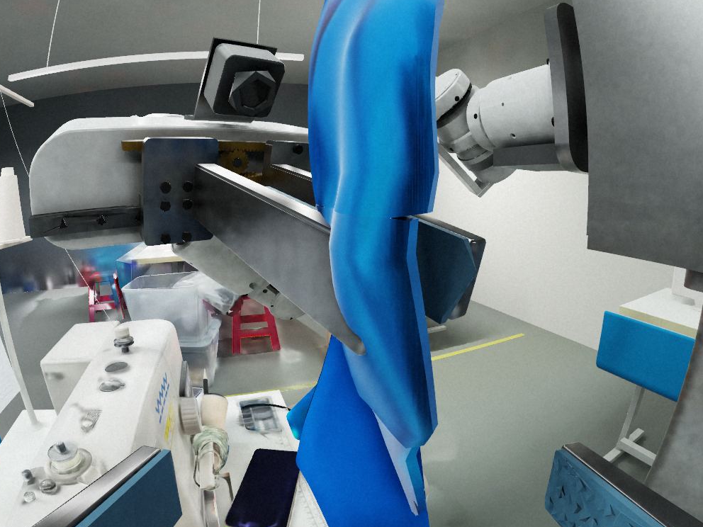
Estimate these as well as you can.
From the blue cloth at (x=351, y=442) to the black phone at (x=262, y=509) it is 389 mm.
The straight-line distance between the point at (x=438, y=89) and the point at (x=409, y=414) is 437 mm.
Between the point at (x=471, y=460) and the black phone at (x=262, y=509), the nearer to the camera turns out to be the black phone at (x=262, y=509).
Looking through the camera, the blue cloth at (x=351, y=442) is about 88 mm away.
